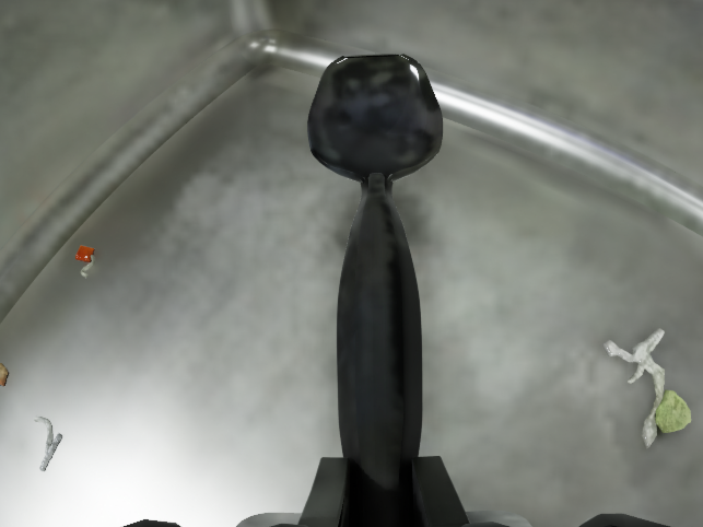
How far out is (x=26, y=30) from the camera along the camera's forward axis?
5.62 inches

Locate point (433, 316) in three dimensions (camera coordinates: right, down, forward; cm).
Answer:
(3.4, 2.2, 17.6)

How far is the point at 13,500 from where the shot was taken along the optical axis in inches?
5.12

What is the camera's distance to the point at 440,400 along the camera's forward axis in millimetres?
158

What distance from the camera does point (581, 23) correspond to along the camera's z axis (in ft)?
0.548

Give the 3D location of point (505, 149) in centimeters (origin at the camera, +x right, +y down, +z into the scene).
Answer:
(8.7, -6.5, 22.7)

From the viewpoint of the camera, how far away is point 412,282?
0.424ft

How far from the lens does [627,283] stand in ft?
0.583

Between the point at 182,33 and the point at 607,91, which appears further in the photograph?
the point at 182,33

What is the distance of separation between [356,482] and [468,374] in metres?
0.084

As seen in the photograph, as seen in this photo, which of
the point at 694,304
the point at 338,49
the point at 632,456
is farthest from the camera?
the point at 338,49

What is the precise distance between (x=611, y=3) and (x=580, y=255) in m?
0.126

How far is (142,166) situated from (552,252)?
0.761ft

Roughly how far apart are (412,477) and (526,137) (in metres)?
0.205

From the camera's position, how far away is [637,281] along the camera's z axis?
0.178 meters

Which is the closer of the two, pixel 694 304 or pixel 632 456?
pixel 632 456

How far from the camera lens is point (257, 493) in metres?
0.140
